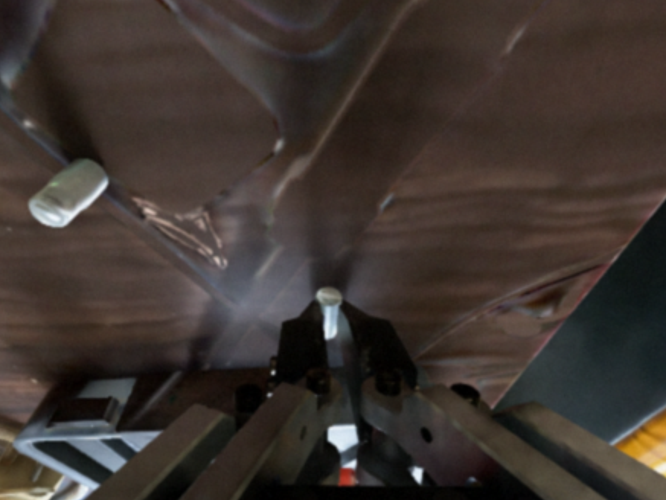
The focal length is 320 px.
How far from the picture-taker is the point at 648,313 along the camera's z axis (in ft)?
2.123

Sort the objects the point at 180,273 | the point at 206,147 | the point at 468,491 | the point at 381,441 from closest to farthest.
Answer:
the point at 468,491
the point at 381,441
the point at 206,147
the point at 180,273

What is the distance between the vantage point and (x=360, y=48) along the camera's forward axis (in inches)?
3.14

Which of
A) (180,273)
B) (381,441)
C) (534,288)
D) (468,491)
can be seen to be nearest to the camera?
(468,491)

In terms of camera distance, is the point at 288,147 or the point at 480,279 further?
the point at 480,279

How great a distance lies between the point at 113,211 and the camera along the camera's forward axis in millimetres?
98

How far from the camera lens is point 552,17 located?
3.19 inches

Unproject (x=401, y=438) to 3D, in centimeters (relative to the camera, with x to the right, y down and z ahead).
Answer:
(1.1, 3.3, 5.6)

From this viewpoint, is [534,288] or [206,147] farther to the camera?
[534,288]

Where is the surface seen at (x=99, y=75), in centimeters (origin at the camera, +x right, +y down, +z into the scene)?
(-5.8, -4.2, 7.6)

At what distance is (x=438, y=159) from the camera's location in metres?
0.099

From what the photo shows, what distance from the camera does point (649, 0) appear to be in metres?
0.082

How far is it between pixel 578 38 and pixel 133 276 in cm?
14.8

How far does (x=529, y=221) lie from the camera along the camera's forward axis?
0.115 metres

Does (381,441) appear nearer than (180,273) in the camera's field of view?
Yes

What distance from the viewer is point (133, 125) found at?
83 millimetres

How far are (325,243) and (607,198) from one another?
88 mm

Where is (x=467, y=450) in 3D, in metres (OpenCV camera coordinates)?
(0.017, 0.027, 0.044)

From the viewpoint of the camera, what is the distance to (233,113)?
0.085 m

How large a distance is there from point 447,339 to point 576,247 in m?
0.061

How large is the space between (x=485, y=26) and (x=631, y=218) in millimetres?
83

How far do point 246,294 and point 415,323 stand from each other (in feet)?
0.245

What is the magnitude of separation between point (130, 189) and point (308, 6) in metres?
0.069
